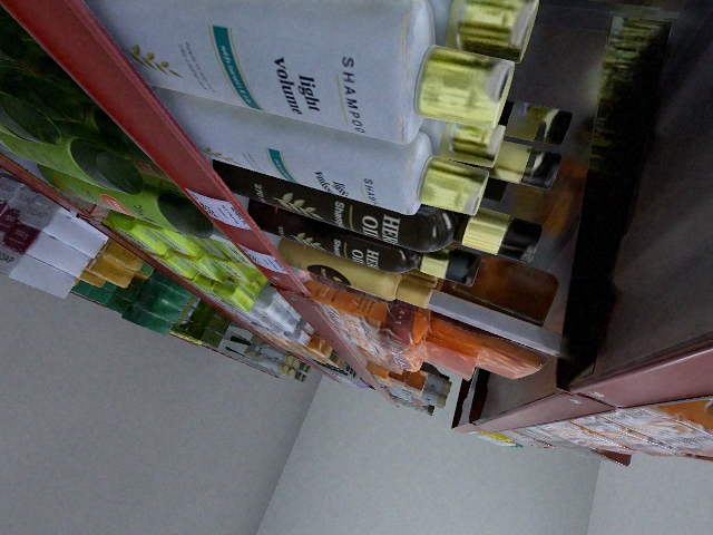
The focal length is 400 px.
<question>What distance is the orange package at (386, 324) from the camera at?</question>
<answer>17in</answer>
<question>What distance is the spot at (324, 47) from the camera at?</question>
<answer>5in</answer>
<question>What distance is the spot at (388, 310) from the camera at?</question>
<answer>18in</answer>
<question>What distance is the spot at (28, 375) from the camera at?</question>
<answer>51in</answer>
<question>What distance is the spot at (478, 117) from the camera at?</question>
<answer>5in</answer>
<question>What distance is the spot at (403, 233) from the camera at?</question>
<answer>10in</answer>
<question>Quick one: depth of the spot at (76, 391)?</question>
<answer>58in</answer>
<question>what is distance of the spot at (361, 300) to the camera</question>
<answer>18in</answer>
